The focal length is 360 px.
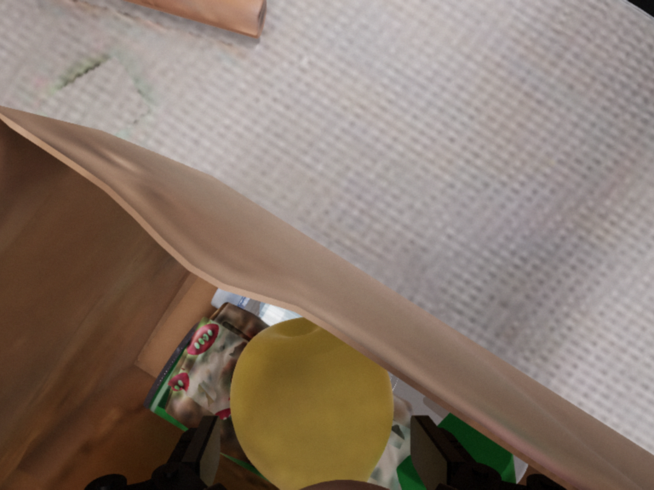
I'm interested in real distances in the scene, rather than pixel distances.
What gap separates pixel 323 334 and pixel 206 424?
0.06 m

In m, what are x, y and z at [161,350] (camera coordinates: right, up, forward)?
(-0.133, -0.085, 0.279)

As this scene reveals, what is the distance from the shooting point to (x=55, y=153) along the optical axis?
37 millimetres

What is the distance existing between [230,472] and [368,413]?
15.0 centimetres

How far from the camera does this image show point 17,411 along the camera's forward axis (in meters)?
0.12

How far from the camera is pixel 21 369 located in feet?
0.32

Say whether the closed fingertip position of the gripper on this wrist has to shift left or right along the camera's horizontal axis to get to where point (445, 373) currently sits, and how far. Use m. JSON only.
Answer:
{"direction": "right", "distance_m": 0.024}

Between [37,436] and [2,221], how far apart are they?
176mm

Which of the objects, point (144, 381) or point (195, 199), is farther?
point (144, 381)

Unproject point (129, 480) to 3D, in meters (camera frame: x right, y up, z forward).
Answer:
(-0.105, -0.125, 0.183)

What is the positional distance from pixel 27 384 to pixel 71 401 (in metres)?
0.09

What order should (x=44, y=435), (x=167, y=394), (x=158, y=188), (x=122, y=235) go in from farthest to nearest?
(x=167, y=394) > (x=44, y=435) > (x=122, y=235) > (x=158, y=188)

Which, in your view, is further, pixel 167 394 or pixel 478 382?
pixel 167 394

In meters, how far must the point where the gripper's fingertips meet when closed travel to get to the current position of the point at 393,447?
0.06

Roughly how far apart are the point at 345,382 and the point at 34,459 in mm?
157

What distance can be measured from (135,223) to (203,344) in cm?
12.2

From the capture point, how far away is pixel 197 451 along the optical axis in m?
0.13

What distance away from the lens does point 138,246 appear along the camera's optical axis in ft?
0.44

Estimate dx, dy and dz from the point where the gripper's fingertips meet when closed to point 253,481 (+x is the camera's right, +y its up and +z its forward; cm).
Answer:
(-4.4, -7.4, 7.3)

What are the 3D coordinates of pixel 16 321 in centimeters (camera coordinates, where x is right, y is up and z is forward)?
(-7.3, -1.8, 7.8)

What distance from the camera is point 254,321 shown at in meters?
0.22

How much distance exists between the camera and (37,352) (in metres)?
0.10

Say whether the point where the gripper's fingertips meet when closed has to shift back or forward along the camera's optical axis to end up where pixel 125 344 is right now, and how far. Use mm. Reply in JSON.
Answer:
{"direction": "forward", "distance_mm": 60}

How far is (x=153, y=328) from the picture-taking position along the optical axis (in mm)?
277

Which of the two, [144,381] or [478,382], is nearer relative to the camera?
[478,382]

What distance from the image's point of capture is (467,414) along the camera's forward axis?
0.139 feet

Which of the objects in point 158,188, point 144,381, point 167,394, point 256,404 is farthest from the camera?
point 144,381
